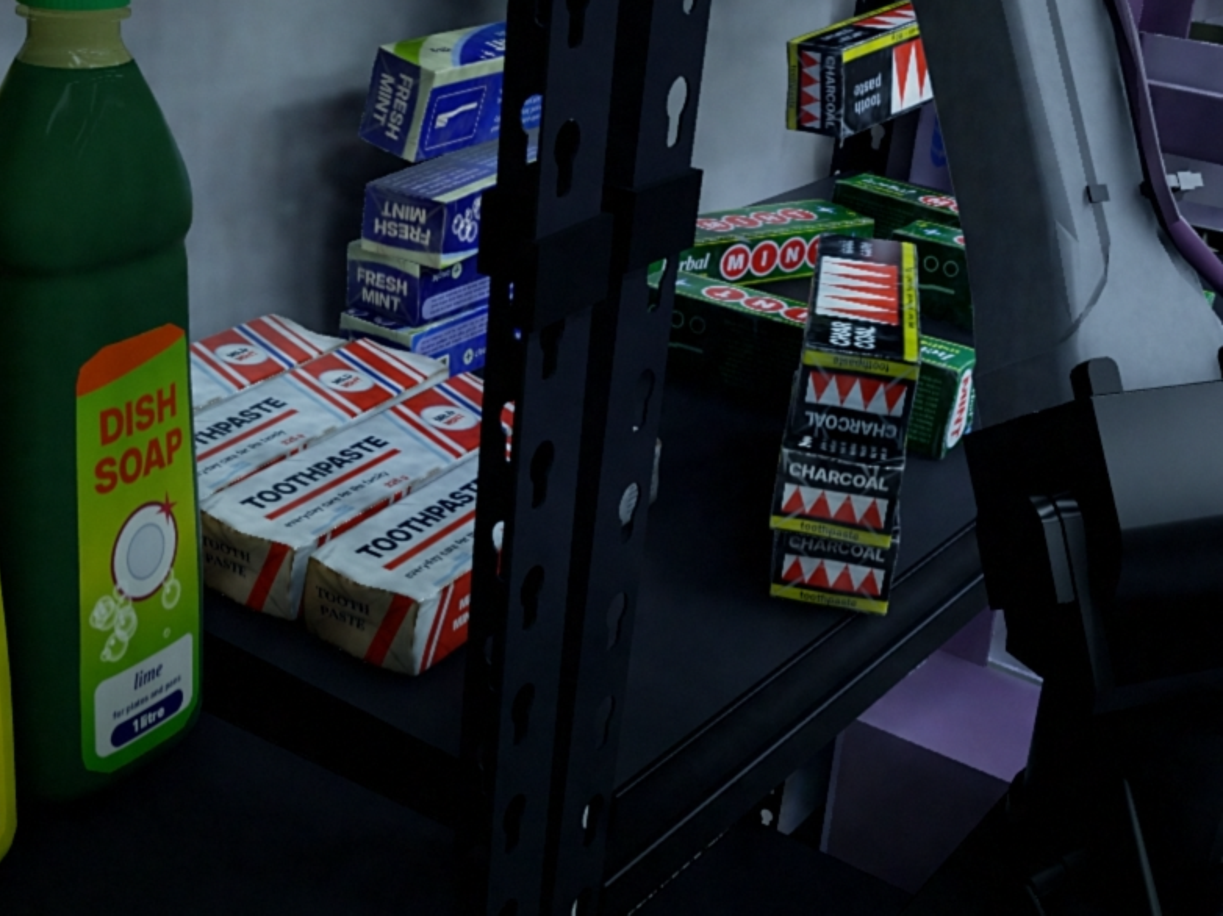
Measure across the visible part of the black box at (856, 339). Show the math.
True span ≈ 4.6 cm
Edges: (804, 332), (921, 349)
Apparent span = √((921 - 804)² + (349 - 332)²) = 118 px
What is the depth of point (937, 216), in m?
1.142
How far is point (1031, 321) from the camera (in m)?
0.533
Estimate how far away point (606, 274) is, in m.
0.478
